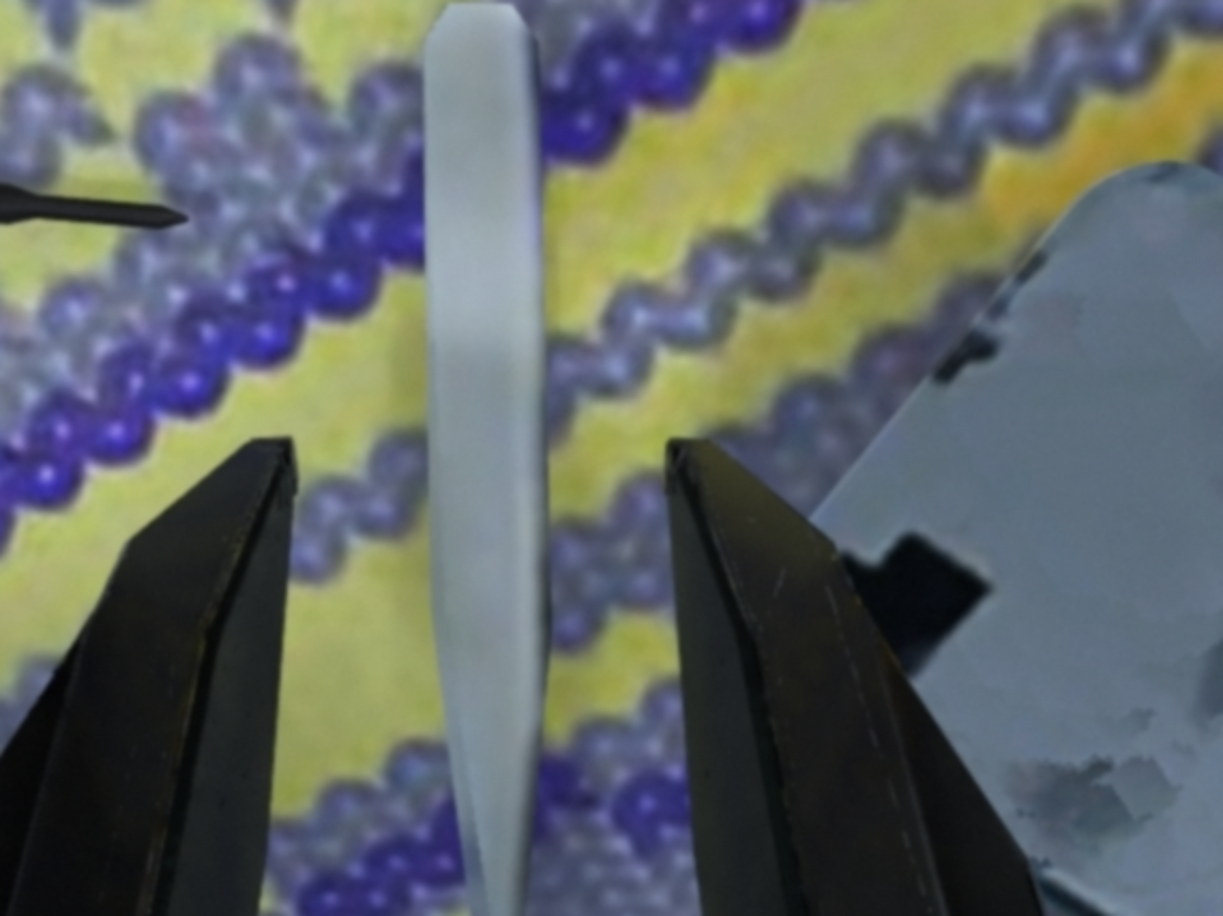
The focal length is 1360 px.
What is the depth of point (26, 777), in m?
0.083
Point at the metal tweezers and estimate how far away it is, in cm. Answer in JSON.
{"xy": [490, 254], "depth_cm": 13.2}
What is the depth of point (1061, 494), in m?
0.142
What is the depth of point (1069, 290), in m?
0.135
